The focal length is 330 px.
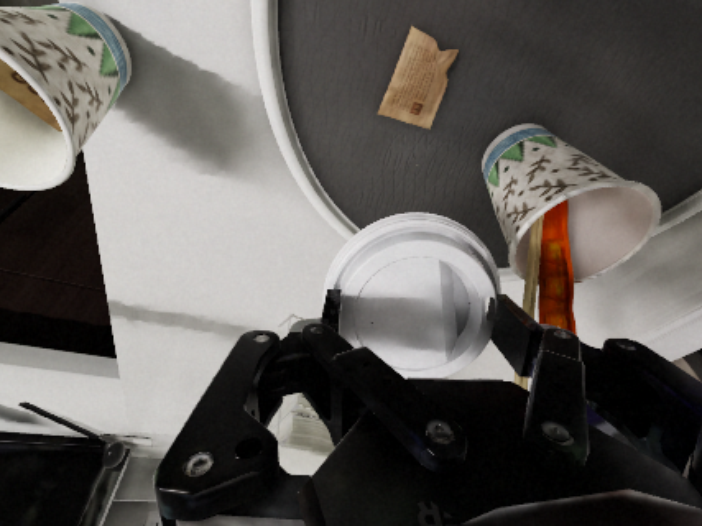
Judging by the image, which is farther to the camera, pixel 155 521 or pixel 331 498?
pixel 155 521

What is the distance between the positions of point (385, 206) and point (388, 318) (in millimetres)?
191

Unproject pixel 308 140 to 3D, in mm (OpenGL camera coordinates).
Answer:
(-36, 103, -278)

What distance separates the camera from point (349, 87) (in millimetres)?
250

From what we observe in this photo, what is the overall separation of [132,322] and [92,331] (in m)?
0.314

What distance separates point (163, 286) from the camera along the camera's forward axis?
437mm

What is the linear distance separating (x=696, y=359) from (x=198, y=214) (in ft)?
2.058

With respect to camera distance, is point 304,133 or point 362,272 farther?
point 304,133

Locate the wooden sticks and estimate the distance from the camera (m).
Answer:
(526, 286), 0.230 m

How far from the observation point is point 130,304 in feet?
1.520

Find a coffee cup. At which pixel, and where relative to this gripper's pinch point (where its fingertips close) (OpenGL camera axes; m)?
[625,211], offset (0.155, 0.055, -0.052)

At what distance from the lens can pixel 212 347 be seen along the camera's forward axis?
21.73 inches

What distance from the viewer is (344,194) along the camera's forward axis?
0.318m

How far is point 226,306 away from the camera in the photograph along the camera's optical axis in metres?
0.472

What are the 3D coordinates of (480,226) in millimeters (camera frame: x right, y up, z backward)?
(138, 40, -350)

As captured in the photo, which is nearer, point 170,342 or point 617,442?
point 617,442

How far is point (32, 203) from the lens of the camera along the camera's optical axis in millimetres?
846

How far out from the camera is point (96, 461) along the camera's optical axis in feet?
2.844

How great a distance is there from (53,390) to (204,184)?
0.636 m
